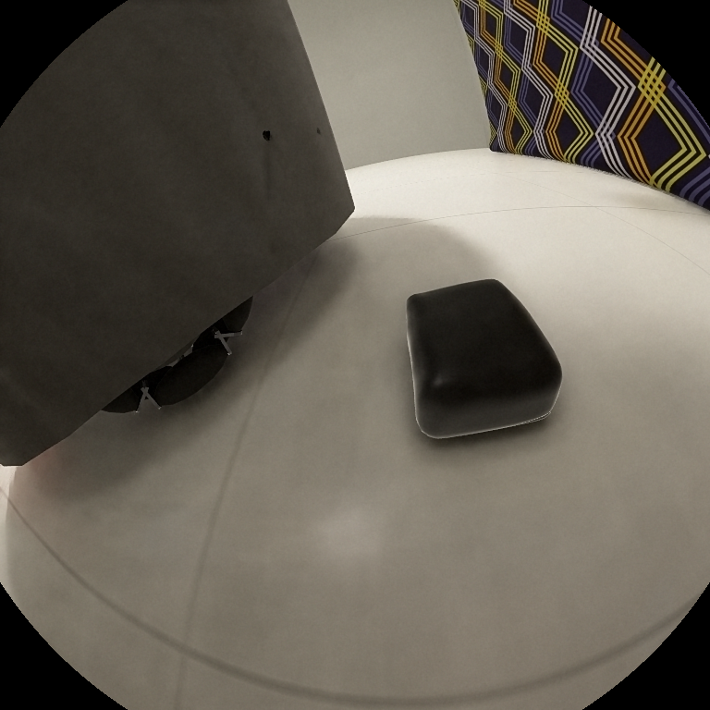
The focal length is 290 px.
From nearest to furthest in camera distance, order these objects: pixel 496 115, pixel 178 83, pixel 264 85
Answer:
pixel 178 83
pixel 264 85
pixel 496 115

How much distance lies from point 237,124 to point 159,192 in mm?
55

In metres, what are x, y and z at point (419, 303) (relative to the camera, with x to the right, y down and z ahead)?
(0.030, -0.024, 0.133)

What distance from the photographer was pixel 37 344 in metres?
0.07

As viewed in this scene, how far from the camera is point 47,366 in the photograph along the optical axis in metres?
0.08

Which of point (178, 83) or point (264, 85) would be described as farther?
point (264, 85)

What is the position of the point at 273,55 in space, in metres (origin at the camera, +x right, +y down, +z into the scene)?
(-0.051, -0.187, 0.106)

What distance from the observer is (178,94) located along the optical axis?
0.07 m

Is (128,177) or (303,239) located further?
(303,239)

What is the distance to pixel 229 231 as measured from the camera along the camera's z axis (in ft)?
0.40

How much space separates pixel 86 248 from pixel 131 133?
52mm

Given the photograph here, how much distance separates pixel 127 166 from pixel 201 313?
3.05 inches

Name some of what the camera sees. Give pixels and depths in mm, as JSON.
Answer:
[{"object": "black block", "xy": [468, 328], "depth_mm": 105}]

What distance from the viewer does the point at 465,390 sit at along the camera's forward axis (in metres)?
0.09

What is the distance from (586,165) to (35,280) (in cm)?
118.8

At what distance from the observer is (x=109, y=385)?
100mm

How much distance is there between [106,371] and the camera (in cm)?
9.7

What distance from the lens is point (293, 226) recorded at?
0.508ft
